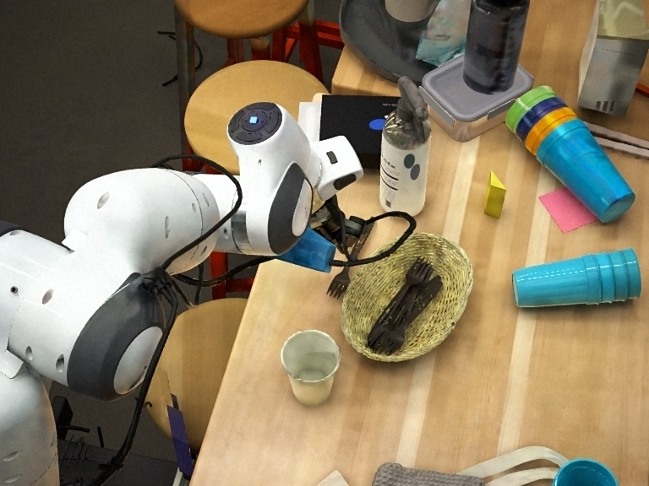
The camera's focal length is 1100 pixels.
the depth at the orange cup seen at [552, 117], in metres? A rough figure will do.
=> 1.7 m
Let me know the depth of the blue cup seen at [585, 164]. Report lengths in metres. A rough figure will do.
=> 1.7 m
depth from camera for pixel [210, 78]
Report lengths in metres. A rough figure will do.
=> 2.1 m
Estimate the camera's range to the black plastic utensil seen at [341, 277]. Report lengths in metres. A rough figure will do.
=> 1.7 m
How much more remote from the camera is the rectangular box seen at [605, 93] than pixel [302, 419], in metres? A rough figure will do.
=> 0.2 m
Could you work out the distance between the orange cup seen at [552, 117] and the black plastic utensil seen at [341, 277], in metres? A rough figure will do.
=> 0.4 m
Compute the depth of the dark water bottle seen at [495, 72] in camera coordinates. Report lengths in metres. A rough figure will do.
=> 1.7 m
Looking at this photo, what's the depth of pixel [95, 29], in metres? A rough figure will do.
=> 3.3 m
